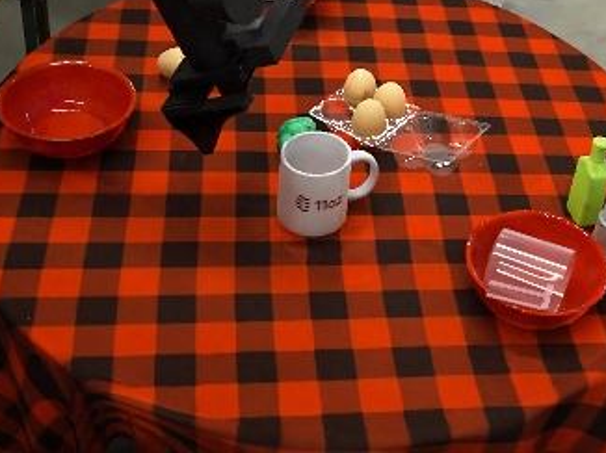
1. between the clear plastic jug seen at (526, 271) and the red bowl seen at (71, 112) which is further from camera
the red bowl
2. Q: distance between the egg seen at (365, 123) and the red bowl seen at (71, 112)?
about 0.4 m
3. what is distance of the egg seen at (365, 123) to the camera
about 1.4 m
